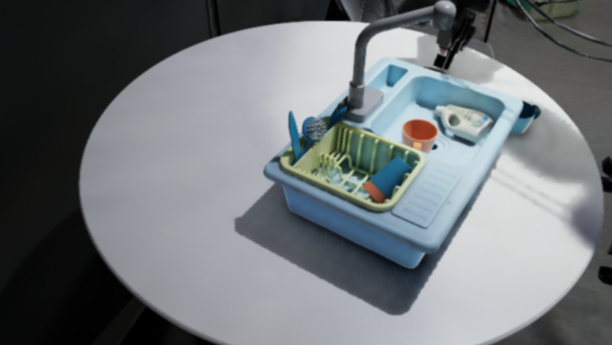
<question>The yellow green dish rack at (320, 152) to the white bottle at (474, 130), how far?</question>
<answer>10.7 in.</answer>
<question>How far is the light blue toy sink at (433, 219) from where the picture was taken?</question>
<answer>27.2 in.</answer>
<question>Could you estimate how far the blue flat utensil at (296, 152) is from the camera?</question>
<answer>30.5 in.</answer>
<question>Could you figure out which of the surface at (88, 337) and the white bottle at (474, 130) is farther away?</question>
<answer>The surface at (88, 337).</answer>
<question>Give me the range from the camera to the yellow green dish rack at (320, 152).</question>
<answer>32.1 in.</answer>
